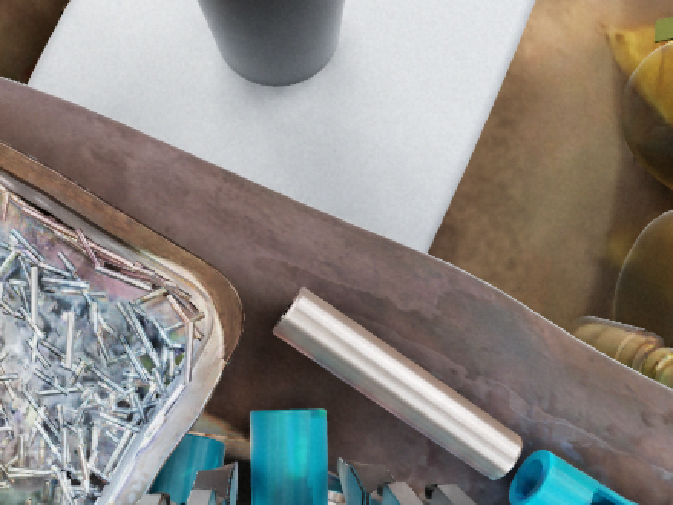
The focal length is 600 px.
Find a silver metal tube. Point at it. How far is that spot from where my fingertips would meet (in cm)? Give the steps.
Where the fingertips would meet: at (287, 466), depth ≈ 22.8 cm
Silver metal tube: at (448, 410), depth ≈ 22.1 cm
Forward = object depth - fingertip depth = 22.1 - 22.8 = -0.7 cm
Right of the fingertips ≈ 6.1 cm
Down from the fingertips ≈ -2.2 cm
Distance = √(forward² + right² + down²) = √((-0.7)² + 6.1² + (-2.2)²) = 6.5 cm
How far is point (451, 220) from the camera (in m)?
0.833
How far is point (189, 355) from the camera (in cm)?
20.4
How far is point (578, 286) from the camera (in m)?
0.830
